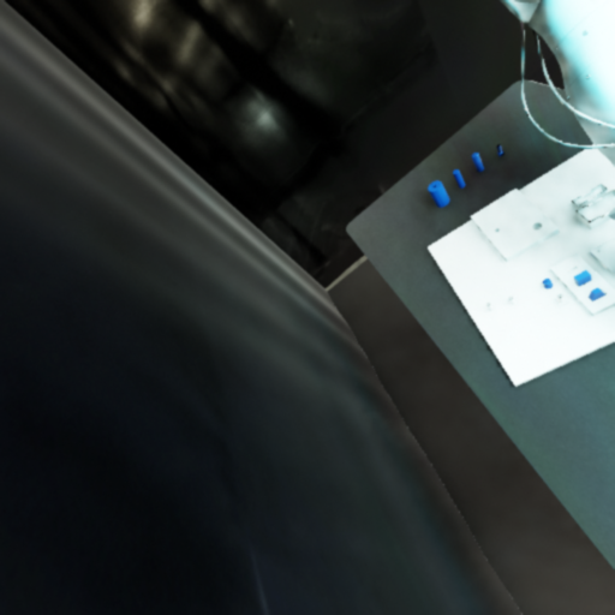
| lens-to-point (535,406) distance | 63.2 cm |
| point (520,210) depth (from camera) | 80.3 cm |
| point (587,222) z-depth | 70.6 cm |
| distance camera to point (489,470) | 128.0 cm |
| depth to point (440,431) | 143.2 cm |
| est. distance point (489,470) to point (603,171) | 95.7 cm |
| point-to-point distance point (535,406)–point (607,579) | 77.3 cm |
